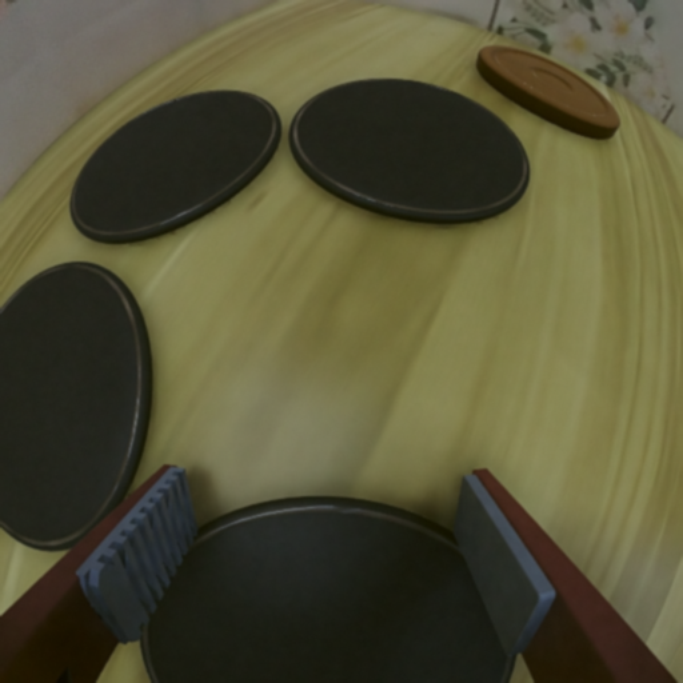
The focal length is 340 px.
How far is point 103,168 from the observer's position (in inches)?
4.92

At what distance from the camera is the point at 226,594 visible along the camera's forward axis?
0.07 meters

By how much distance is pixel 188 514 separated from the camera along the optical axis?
0.237ft

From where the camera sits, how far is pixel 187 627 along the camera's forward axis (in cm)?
6.3

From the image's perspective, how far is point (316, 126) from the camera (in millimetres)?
129

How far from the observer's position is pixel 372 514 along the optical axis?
77 millimetres

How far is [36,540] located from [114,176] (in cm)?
15.3

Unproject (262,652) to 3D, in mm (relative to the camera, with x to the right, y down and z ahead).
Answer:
(-21, 82, 62)

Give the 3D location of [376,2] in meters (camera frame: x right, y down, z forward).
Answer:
(0.037, -0.356, 0.231)

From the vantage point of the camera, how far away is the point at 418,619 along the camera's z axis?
66mm

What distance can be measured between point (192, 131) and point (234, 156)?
3.7cm

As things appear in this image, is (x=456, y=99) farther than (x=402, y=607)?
Yes

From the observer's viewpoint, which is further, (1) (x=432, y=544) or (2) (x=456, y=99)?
(2) (x=456, y=99)

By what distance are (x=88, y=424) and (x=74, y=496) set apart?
0.02 meters

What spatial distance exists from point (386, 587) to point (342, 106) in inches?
7.28

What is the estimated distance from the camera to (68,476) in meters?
0.08

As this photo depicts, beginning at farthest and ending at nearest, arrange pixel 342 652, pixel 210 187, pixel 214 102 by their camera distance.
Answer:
pixel 214 102, pixel 210 187, pixel 342 652

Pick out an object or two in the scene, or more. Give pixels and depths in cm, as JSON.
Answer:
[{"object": "brown round lid", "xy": [546, 88], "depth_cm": 14.8}, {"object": "black coaster", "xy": [359, 156], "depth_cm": 12.1}]
